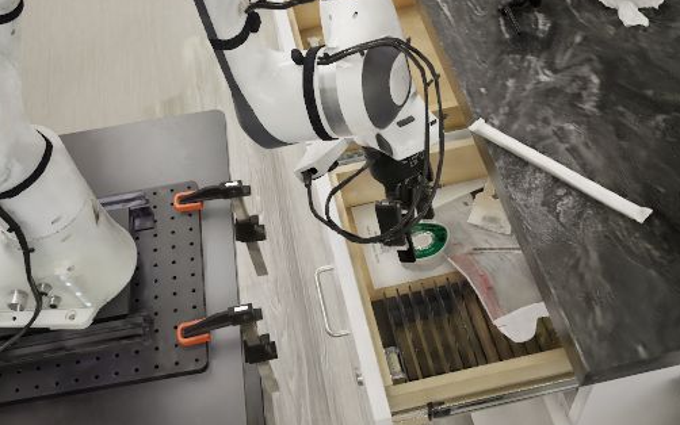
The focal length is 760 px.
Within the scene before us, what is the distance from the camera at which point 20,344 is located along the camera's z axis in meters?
0.941

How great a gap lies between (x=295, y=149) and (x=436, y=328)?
4.189ft

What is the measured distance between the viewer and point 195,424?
891mm

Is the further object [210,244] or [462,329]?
[210,244]

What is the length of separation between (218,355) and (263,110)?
0.333 metres

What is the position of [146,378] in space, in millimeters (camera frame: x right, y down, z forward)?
(-237, 204, 920)

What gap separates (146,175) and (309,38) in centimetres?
39.7

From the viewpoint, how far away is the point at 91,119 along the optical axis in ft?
7.540

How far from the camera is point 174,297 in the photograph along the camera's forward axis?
0.986 meters

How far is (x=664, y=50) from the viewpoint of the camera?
3.394 feet

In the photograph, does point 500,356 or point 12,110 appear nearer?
point 12,110

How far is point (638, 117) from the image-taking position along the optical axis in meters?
0.968

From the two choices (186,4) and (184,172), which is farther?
(186,4)

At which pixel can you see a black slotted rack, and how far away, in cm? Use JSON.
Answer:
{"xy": [389, 317], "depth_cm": 97.1}

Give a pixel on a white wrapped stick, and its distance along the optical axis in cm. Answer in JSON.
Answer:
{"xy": [627, 211], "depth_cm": 87.1}

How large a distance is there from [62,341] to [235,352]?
21.4 centimetres

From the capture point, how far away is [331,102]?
2.497ft

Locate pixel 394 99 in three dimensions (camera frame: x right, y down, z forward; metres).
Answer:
(0.055, -0.114, 0.774)

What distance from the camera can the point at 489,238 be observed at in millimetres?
1047
